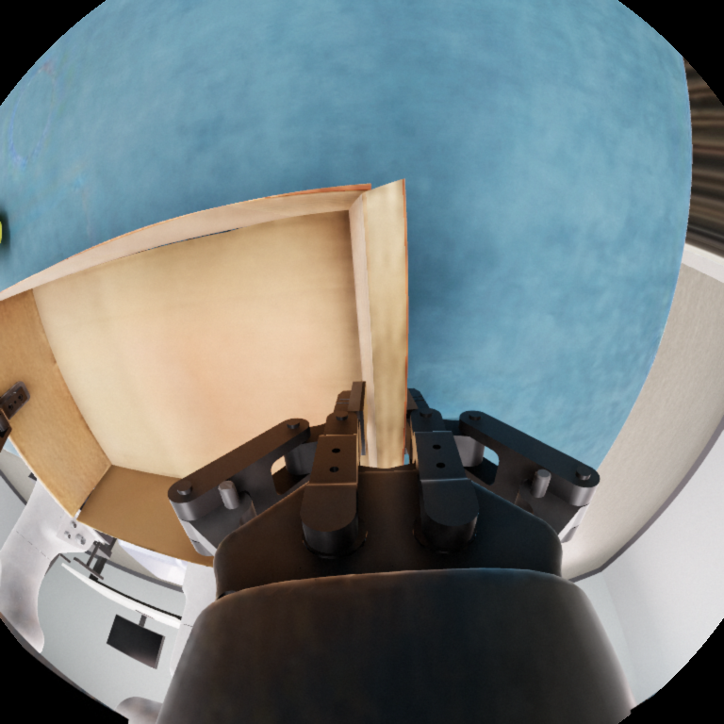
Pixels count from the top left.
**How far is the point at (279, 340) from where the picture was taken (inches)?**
approx. 8.0 in

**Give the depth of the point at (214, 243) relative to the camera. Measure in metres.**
approx. 0.170 m

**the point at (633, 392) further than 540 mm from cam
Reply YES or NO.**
NO

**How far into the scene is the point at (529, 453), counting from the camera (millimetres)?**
approx. 83 mm

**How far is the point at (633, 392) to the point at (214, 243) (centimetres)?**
approx. 40.5 cm

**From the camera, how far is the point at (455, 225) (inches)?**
approx. 6.7 in

